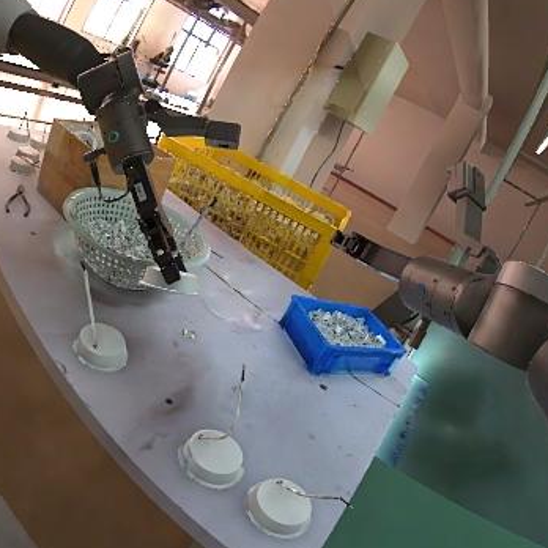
Operator: Does the camera see the blue plastic bin at pixel [309, 337] from a shorter distance than the white round lamp housing at pixel [99, 355]? Answer in JSON.
Robot: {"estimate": false}
Operator: the pale green basket at pixel [74, 222] or the spot at [210, 485] nearer to camera
Answer in JSON.
Robot: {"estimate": "spot at [210, 485]"}
Operator: What depth does the camera see the spot at [476, 355] at (m)? Answer in JSON.
Robot: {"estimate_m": 1.186}
Operator: Looking at this photo, what's the depth of the spot at [266, 277] (m)? Answer in JSON.
Robot: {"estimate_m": 0.872}
Operator: How far away from the viewer does the spot at [88, 158] sit (m)? Answer in JSON.
Robot: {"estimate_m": 0.423}
Operator: camera to the spot at [495, 444] distance pls
Give it in m. Answer in JSON.
Robot: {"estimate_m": 0.707}
